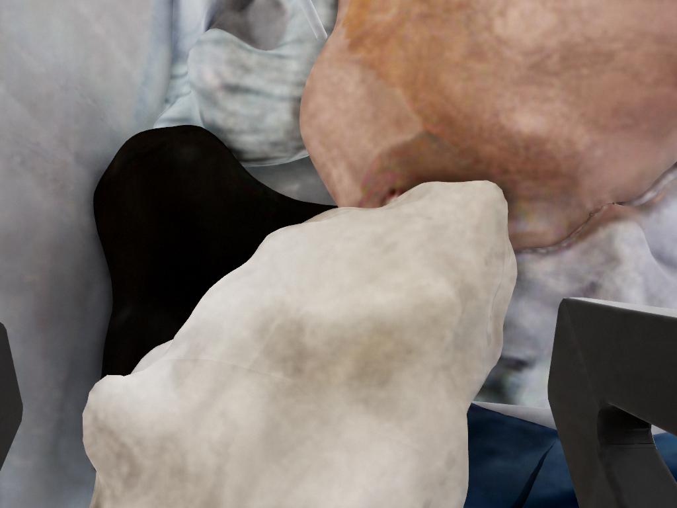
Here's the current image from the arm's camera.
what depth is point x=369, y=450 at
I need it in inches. 5.0 in
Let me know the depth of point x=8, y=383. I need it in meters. 0.078 m
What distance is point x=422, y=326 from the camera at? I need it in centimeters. 14.0 cm
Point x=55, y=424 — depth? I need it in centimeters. 24.8 cm
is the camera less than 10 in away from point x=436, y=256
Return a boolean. True
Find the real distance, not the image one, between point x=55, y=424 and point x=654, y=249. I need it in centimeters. 23.4 cm
